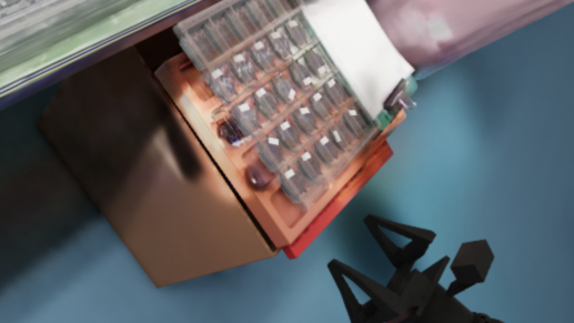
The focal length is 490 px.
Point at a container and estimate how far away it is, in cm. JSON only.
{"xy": [211, 82], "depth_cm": 71.5}
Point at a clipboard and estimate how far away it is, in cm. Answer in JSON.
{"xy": [344, 8], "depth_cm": 94.4}
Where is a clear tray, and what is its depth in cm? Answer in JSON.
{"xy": [270, 80], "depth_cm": 78.6}
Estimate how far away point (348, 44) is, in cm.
92.4
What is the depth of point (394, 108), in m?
0.972
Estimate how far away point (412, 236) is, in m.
0.569
